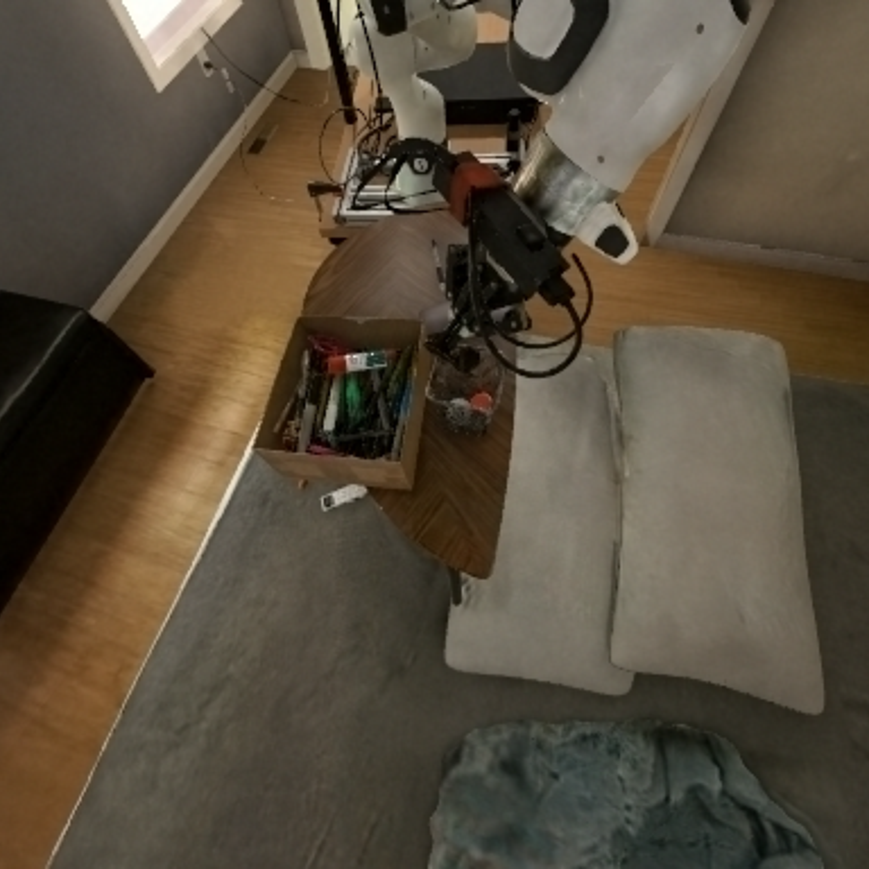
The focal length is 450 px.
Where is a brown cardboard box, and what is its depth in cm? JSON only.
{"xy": [347, 471], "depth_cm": 61.9}
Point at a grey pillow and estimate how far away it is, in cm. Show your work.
Position in the image: (686, 480)
Edges: (716, 685), (721, 328)
Size in pixels = √((721 - 716)² + (685 - 328)²) = 357 px
Actual size ≈ 71.6 cm
Depth = focal length × actual size / size in pixels = 450 × 71.6 / 357 = 90.3 cm
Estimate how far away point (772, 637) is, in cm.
77.3
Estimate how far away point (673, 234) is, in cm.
200.5
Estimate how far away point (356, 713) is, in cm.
95.4
